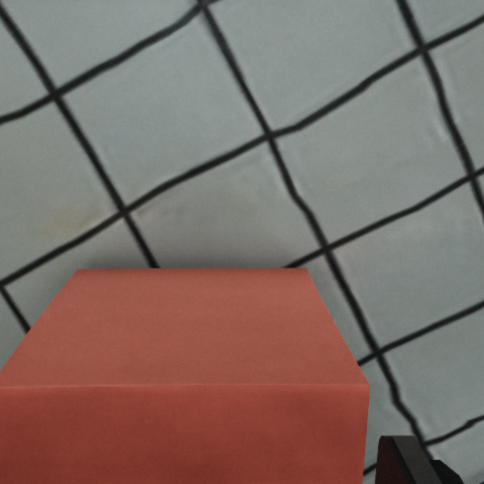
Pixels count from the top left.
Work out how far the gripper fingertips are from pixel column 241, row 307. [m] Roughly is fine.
approximately 0.04 m
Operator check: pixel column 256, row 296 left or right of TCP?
right
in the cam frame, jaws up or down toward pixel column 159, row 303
up
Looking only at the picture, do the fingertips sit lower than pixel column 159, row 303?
yes
